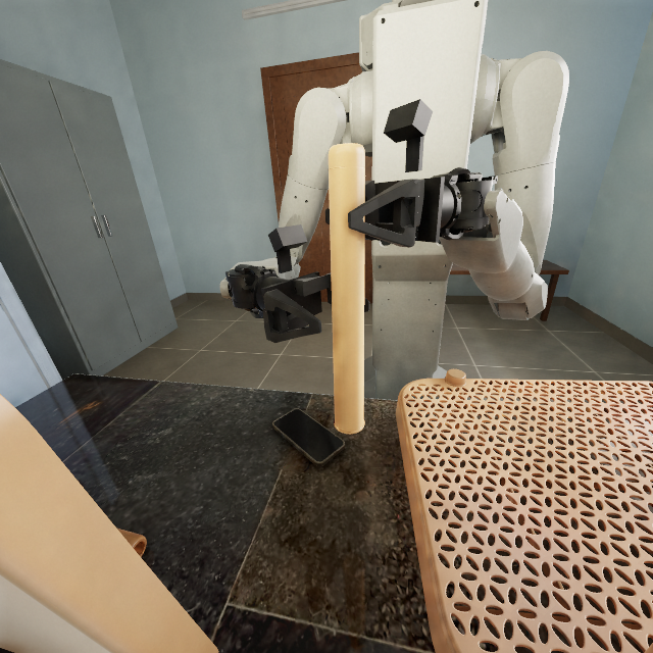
[request] In terms of distance to the camera, which is greater: the point at (473, 247) or the black phone at (297, 425)?
[reply] the black phone at (297, 425)
[request] Please compute the straight-line distance between the black phone at (297, 425) and the point at (341, 487).
[reply] 17.0 cm
[request] Q: distance between the point at (57, 536) and the point at (417, 473)?
[reply] 35.8 cm
[request] Checking: how far is the point at (556, 79) from my camera right now?
[reply] 55.1 cm
[request] Q: distance between the point at (509, 115) and the point at (261, 300)?
[reply] 62.5 cm
[request] how far away is the point at (261, 300) from the camera in this shot
[reply] 43.4 cm
[request] Of the point at (57, 536) and the point at (509, 115), which is a longer way from the camera?
[reply] the point at (509, 115)
[request] Is the camera closer to the point at (417, 473) than to the point at (341, 487)? True or false?
[reply] true
